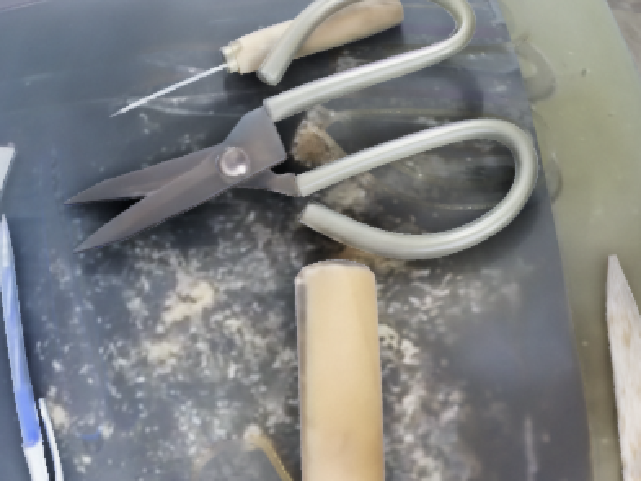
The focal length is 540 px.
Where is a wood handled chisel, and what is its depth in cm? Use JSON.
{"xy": [344, 429], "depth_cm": 18.5}
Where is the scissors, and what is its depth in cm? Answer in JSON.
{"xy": [232, 168], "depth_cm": 21.9}
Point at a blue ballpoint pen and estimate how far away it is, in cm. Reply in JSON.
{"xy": [25, 385], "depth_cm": 20.9}
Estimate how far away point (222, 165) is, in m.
0.218
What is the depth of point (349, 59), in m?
0.253
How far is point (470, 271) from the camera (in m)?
0.229
